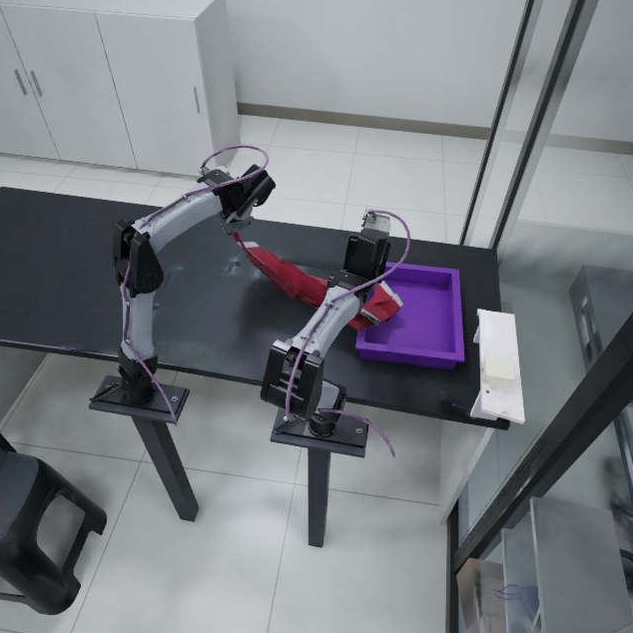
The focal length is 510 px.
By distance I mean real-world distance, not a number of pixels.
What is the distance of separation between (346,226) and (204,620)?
6.830 ft

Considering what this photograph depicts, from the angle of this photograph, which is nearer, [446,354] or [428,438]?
[446,354]

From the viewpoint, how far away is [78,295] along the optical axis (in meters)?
1.539

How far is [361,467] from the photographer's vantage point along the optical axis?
1.961 metres

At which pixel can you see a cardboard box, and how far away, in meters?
[468,585], 1.432 meters

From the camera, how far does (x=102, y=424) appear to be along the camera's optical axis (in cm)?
207.2

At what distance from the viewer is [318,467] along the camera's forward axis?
1316 mm

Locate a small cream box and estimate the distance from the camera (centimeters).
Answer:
(493, 371), 118.3 centimeters

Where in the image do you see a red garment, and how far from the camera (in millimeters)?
(274,269), 1467 millimeters

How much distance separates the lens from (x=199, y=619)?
161.0cm

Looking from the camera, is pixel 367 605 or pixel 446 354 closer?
pixel 446 354

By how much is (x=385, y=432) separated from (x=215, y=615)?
88.8 cm

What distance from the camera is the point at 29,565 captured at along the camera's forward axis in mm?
1423

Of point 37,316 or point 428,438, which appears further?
point 428,438

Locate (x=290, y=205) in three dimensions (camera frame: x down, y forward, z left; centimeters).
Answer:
(-67.6, 310.2, 16.0)

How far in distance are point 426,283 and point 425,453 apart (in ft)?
2.543

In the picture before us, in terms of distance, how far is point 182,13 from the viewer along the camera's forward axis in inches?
102.06

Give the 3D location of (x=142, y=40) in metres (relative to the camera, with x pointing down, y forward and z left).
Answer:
(-1.437, 2.660, 0.906)

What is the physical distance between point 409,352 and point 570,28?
0.906 meters

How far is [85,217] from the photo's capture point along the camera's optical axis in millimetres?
1797
